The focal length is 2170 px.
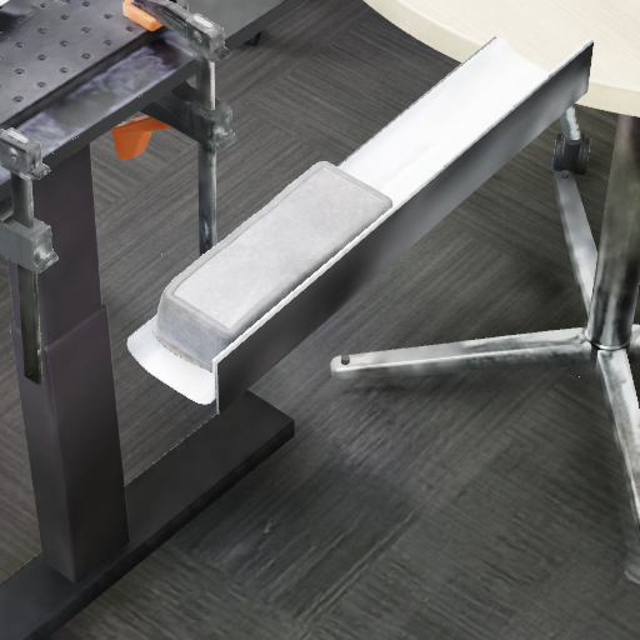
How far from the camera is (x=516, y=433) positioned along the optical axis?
245.4cm

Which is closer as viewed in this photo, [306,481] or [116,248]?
[306,481]

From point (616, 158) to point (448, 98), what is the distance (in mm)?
1185

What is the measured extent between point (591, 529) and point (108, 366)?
608mm

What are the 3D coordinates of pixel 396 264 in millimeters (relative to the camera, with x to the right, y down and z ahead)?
(94, -68, 2649)

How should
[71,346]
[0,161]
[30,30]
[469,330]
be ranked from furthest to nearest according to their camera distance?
[469,330] → [71,346] → [30,30] → [0,161]

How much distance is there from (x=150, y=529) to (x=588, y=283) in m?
0.649

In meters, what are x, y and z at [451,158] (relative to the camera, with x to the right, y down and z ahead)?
(0.065, -0.080, 1.077)

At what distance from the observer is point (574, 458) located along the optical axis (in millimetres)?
2429

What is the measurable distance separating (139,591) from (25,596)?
0.145 meters

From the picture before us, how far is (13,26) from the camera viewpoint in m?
1.793

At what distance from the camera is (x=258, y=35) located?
2945mm

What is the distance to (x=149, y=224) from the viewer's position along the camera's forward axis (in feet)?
8.819

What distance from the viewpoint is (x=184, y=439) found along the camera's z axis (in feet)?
7.662

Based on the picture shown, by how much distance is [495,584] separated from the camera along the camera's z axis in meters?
2.296

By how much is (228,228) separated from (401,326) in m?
0.270

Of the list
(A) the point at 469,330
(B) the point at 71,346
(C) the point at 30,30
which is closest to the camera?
(C) the point at 30,30

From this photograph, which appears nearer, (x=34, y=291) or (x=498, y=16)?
(x=34, y=291)

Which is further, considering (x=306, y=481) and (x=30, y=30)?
(x=306, y=481)

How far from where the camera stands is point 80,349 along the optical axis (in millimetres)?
2004

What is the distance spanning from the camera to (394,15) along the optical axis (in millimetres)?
1891

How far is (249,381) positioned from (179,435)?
143.1 cm

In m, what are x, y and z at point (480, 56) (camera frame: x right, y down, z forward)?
(0.087, -0.143, 1.176)
